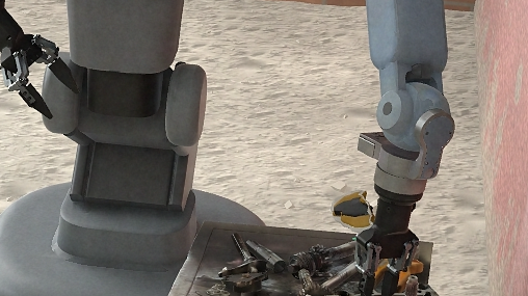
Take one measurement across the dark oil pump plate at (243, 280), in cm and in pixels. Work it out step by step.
Physical span ≈ 6.2 cm
Edge pixels: (221, 284), (261, 282)
Span in the image = sqrt((261 - 221)^2 + (284 - 282)^2) = 40 px
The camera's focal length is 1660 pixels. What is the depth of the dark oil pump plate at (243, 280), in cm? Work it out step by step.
Distance = focal length * physical span / span in the image = 1660 * 6.2 / 40 = 257.3 cm
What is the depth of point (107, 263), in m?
2.991
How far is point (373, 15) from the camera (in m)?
2.327
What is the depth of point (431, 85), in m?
2.322
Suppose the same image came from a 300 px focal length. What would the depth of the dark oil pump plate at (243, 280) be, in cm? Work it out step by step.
Distance = focal length * physical span / span in the image = 300 * 6.2 / 40 = 46.5 cm
